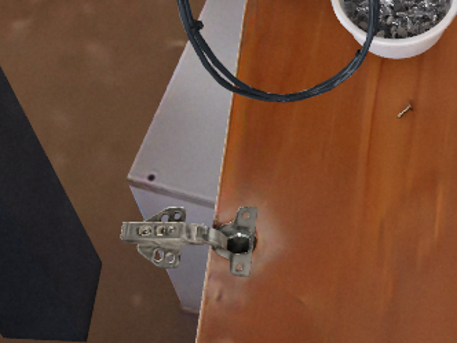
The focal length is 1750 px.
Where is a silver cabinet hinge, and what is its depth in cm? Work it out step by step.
Location: (174, 236)
Endpoints: (123, 241), (252, 241)
Apparent span = 252 - 123 = 129 px
True span: about 10.8 cm
Depth = focal length * true span / apparent span = 1750 * 10.8 / 129 = 146.5 cm
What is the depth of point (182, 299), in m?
2.31
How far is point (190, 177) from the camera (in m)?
2.00
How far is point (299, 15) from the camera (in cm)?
159.5
